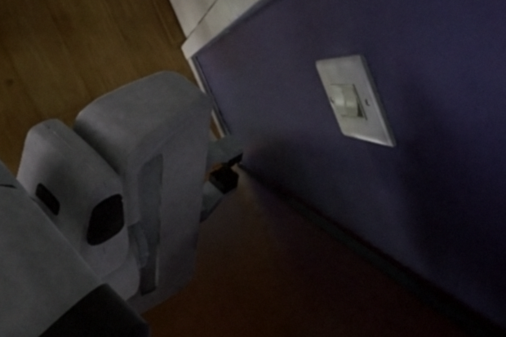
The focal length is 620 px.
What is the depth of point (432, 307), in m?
0.532
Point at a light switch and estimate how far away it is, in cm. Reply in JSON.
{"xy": [352, 71], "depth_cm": 51.1}
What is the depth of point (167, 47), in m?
1.651
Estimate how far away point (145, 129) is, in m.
0.350
